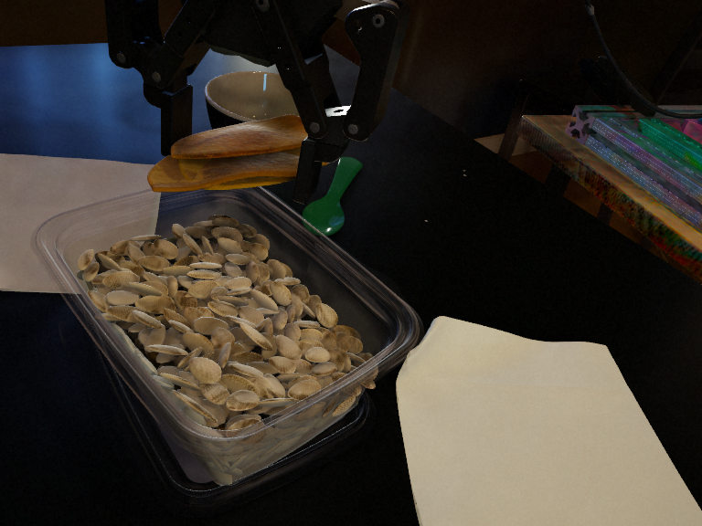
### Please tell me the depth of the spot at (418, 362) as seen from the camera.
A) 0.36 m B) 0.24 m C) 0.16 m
A

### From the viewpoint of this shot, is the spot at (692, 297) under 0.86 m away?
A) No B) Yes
B

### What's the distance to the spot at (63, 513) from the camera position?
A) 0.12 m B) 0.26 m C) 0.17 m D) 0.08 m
B

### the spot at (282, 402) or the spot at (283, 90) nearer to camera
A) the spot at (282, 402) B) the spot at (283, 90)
A

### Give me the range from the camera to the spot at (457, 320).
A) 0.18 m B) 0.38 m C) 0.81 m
B

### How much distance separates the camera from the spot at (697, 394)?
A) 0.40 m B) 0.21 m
A

